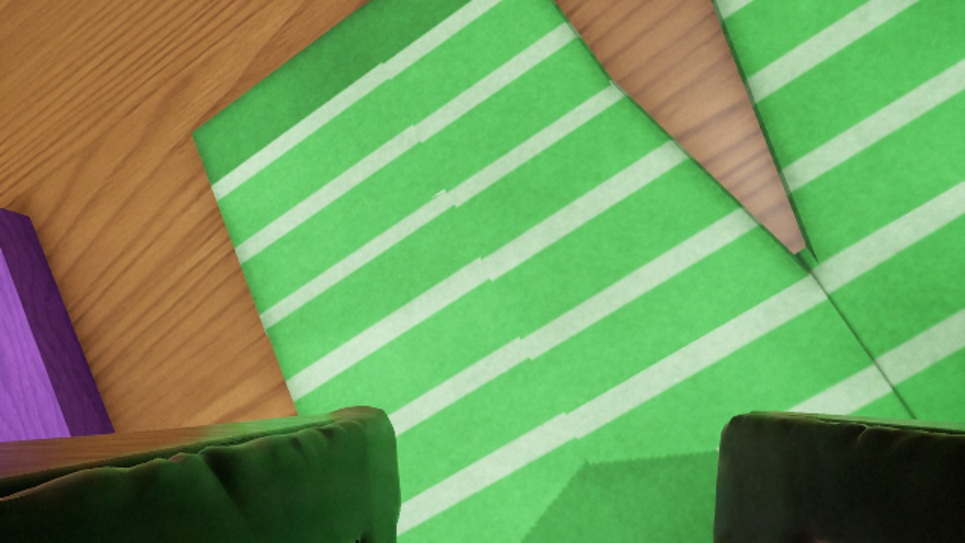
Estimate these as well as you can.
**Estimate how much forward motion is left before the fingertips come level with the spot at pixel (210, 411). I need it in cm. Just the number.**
19.7

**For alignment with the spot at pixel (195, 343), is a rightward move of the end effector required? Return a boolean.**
False

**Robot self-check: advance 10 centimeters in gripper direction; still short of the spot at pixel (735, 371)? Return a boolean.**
True

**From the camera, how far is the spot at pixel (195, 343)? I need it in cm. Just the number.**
29.6

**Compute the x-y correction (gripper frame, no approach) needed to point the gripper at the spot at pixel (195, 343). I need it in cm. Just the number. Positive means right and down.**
(-10.2, 5.8)

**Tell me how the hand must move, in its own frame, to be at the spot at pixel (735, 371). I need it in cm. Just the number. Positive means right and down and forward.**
(5.6, 4.1, 13.6)

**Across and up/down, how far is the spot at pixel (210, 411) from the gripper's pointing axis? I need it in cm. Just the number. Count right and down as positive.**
(-9.5, 7.7)

